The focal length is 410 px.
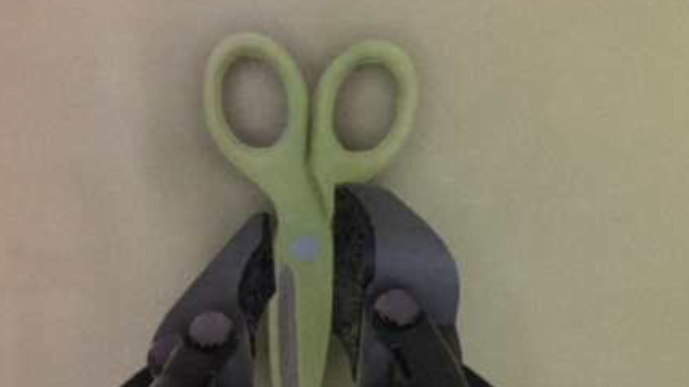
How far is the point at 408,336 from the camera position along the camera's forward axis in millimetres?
74

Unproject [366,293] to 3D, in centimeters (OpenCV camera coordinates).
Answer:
(0.4, 2.1, 8.8)

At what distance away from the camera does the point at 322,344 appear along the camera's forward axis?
0.443 feet

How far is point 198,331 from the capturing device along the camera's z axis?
0.078 meters

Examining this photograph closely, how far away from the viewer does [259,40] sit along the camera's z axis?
0.113 metres

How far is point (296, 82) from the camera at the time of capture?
11.7cm

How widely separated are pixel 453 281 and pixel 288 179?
56 mm

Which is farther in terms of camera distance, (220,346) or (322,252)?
(322,252)

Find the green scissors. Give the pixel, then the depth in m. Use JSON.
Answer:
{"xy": [289, 171], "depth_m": 0.121}

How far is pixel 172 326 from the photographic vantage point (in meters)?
0.089

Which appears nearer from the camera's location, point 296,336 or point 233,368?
point 233,368

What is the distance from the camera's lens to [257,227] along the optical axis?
4.45 inches

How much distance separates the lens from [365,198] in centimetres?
9.6

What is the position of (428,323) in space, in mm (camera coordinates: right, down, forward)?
(15, 23, 76)

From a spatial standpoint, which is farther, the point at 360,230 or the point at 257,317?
the point at 257,317

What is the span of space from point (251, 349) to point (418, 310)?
46 mm
